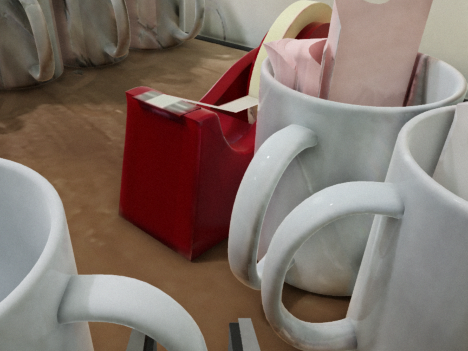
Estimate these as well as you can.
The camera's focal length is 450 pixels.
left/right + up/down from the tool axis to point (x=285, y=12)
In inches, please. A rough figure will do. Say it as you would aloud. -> Two inches right / four inches up
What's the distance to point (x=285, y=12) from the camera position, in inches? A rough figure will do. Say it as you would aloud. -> Ten inches
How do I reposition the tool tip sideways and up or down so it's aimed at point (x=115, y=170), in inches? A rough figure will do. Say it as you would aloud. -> Two inches left / zero inches up
